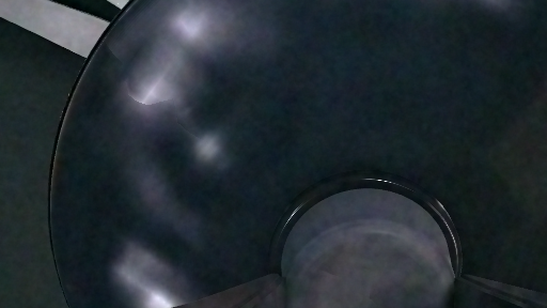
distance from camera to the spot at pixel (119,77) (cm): 10.9
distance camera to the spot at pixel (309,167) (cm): 10.7
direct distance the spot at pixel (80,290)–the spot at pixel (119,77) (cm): 4.0
